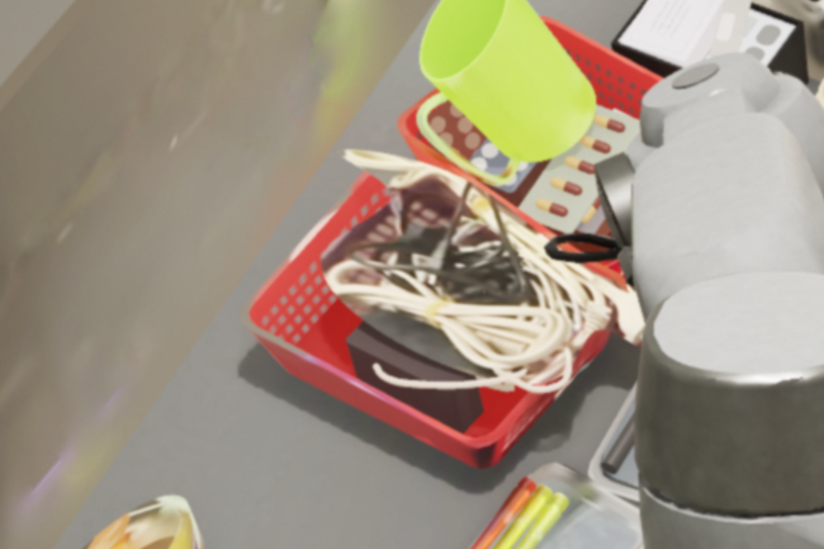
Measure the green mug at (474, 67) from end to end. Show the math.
Real size ~ 10.7 cm
Opposite edges: (433, 13), (546, 160)
Apparent size = sqrt((546 - 433)**2 + (160 - 13)**2) = 185 px
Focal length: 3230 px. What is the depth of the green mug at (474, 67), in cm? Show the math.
Distance from the camera = focal length * real size / apparent size = 3230 * 10.7 / 185 = 186.8 cm
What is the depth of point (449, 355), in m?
1.787
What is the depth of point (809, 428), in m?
1.039
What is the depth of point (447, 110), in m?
1.897
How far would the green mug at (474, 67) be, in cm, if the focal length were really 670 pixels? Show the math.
Distance from the camera = focal length * real size / apparent size = 670 * 10.7 / 185 = 38.8 cm
